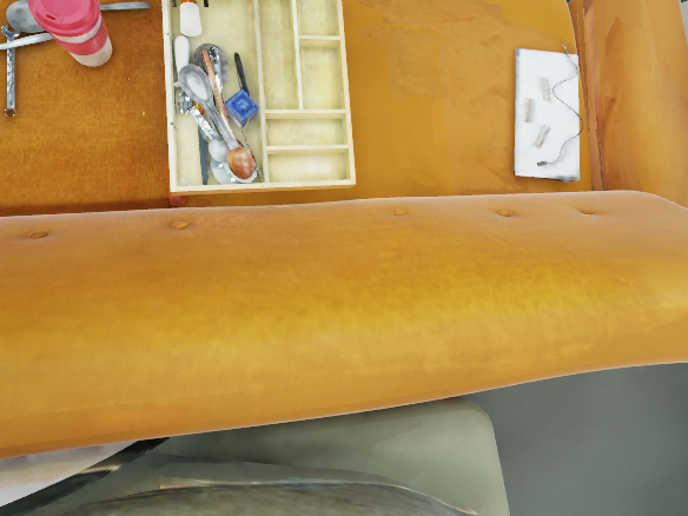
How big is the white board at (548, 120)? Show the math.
Real size ≈ 30.6 cm
Edges: (548, 180), (550, 51)
Apparent size = √((550 - 548)² + (180 - 51)²) = 129 px
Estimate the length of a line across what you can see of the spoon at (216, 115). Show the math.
Real size ≈ 16.0 cm
Edges: (183, 66), (237, 147)
Apparent size = √((237 - 183)² + (147 - 66)²) = 97 px
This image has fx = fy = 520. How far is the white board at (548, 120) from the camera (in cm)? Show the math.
Distance from the camera = focal length × real size / apparent size = 520 × 30.6 / 129 = 123.3 cm
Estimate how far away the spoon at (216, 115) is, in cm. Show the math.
Distance from the camera = focal length × real size / apparent size = 520 × 16.0 / 97 = 85.8 cm
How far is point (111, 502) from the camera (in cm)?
54.4
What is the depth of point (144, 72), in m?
0.968
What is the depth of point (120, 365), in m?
0.519
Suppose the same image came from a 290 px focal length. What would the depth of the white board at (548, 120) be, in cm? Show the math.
Distance from the camera = focal length × real size / apparent size = 290 × 30.6 / 129 = 68.8 cm
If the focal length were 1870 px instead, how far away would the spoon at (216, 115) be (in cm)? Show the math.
Distance from the camera = focal length × real size / apparent size = 1870 × 16.0 / 97 = 308.5 cm
